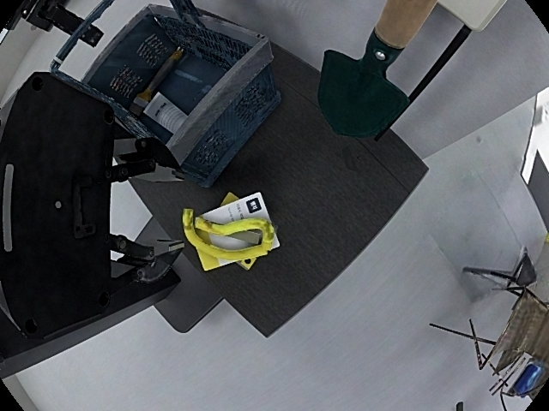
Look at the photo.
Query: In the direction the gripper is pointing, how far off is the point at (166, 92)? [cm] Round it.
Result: The point at (166, 92): 19 cm.
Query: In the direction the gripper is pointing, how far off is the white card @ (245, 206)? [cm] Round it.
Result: The white card @ (245, 206): 12 cm.
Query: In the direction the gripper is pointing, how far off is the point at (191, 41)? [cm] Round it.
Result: The point at (191, 41): 13 cm.
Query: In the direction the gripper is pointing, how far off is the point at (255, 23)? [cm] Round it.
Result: The point at (255, 23): 17 cm.
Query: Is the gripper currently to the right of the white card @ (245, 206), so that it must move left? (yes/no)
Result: No
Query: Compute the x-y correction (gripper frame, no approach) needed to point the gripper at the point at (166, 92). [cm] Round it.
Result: You'd move 16 cm left and 24 cm up.
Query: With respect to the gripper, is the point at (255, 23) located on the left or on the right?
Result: Right, no doubt.
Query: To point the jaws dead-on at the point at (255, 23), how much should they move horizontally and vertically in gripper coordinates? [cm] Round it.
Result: Go 2 cm right and 37 cm up.
